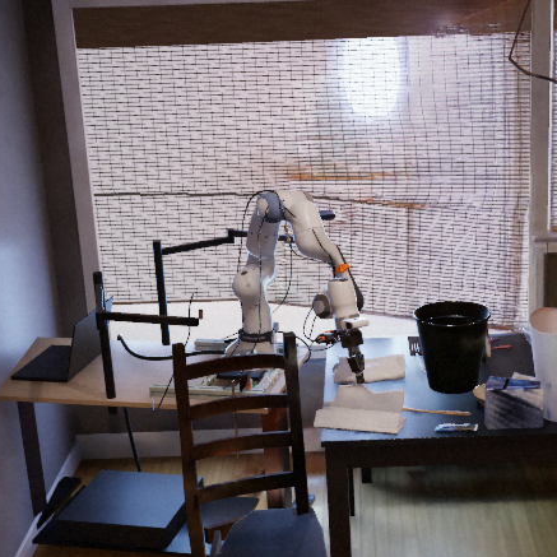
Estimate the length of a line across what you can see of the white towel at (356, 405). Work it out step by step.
Physical span ≈ 27.0 cm
Edges: (323, 402), (402, 410)
Span in the image = √((402 - 323)² + (410 - 402)²) = 79 px
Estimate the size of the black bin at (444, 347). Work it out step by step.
Physical span ≈ 35.0 cm
Edges: (452, 300), (452, 393)
Span in the image = 393 - 300 = 93 px
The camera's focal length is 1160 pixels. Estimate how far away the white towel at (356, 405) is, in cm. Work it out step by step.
Depth = focal length × physical span / span in the image = 1160 × 27.0 / 79 = 396.5 cm
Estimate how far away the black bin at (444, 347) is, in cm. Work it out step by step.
Depth = focal length × physical span / span in the image = 1160 × 35.0 / 93 = 436.6 cm
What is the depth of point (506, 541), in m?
4.59
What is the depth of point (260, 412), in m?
4.05
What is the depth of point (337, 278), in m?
3.87
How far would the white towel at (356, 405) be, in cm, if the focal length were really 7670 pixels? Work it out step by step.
Depth = focal length × physical span / span in the image = 7670 × 27.0 / 79 = 2621.4 cm
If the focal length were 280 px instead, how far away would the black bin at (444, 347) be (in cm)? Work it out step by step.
Depth = focal length × physical span / span in the image = 280 × 35.0 / 93 = 105.4 cm
